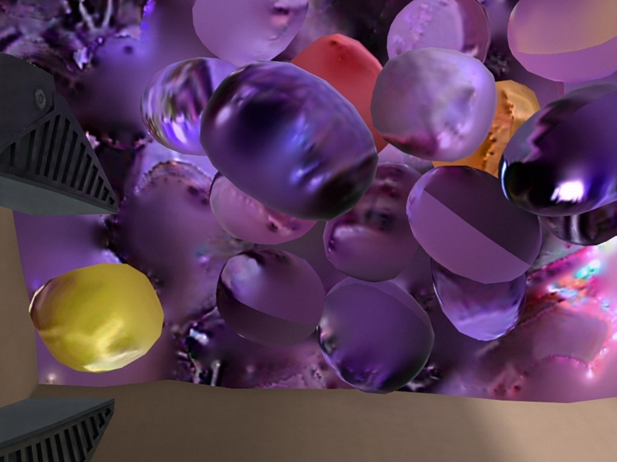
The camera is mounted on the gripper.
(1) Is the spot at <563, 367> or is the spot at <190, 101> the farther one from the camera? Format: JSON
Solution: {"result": "spot at <563, 367>"}
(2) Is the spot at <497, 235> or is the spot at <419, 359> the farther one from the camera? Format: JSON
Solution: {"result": "spot at <419, 359>"}
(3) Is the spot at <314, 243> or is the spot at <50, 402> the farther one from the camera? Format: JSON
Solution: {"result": "spot at <314, 243>"}
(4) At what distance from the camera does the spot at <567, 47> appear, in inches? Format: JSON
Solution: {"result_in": 7.5}
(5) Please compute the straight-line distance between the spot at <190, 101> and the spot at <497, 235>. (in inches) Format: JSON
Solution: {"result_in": 4.1}
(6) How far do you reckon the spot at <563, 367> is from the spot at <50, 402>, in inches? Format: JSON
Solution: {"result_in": 7.7}
